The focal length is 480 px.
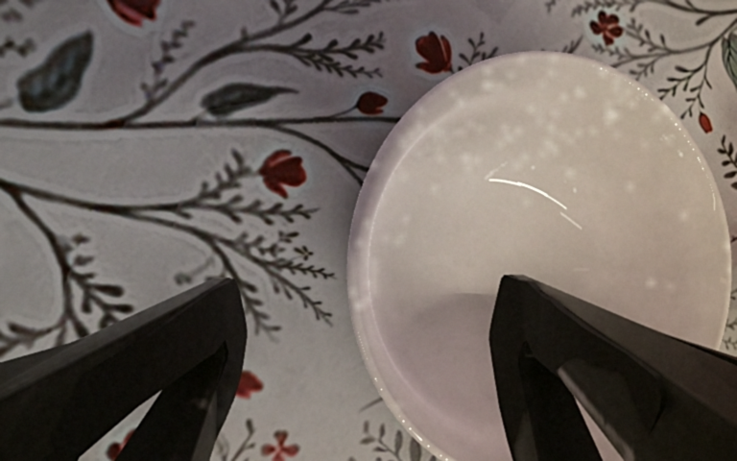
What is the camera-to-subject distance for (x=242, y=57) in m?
0.166

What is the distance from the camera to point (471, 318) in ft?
0.571

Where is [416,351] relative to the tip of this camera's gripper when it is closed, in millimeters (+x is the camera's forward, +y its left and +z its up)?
(63, -16, -25)

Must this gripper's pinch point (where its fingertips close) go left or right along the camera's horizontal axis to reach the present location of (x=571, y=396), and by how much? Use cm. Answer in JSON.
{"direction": "right", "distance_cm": 3.3}

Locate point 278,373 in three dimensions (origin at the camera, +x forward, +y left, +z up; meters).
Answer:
(0.167, 0.031, -0.050)

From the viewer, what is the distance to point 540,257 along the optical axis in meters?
0.180

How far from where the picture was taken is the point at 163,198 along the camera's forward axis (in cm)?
15.9

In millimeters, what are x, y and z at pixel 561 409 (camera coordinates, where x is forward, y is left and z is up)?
(76, -31, -28)

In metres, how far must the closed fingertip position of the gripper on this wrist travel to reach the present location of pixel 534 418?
0.035

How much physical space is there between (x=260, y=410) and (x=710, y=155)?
222mm

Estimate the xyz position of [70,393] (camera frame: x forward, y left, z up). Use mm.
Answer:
(47, 29, -16)

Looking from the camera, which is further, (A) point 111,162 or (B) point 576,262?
(B) point 576,262

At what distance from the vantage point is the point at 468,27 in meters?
0.188

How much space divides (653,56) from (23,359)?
24.5cm

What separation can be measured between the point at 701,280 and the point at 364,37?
139 millimetres

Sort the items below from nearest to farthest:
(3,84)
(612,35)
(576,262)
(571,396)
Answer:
(571,396) → (3,84) → (576,262) → (612,35)

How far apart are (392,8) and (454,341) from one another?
0.125 metres

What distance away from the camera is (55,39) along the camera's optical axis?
0.152 meters

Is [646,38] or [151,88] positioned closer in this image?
[151,88]

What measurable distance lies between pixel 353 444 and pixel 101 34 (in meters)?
0.164

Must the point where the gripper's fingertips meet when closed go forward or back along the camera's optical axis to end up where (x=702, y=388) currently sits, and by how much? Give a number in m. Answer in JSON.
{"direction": "back", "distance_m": 0.053}

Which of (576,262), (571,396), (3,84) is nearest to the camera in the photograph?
(571,396)

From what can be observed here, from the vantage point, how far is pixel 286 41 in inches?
6.71

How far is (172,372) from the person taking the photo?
66 millimetres

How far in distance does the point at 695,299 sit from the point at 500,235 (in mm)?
63

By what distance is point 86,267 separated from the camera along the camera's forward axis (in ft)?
0.501

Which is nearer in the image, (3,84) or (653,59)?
(3,84)
